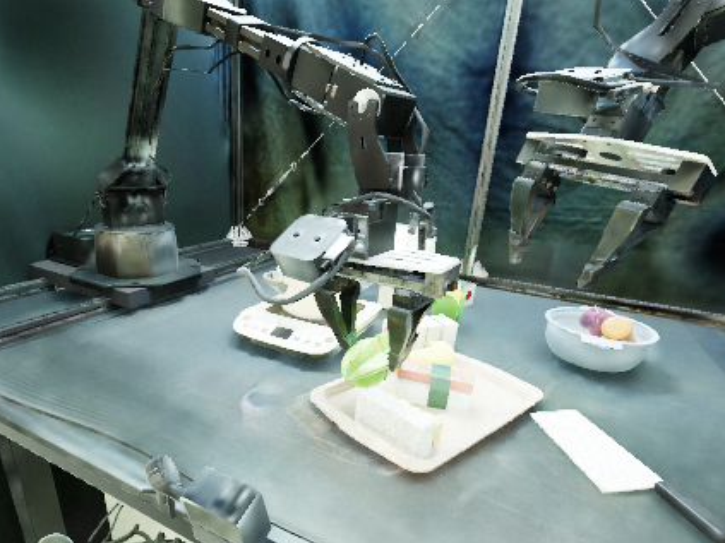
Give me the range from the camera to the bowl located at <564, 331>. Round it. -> About 56cm from the camera.
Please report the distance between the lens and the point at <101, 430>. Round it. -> 34cm.
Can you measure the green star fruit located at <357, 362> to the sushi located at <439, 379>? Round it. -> I get 9cm.
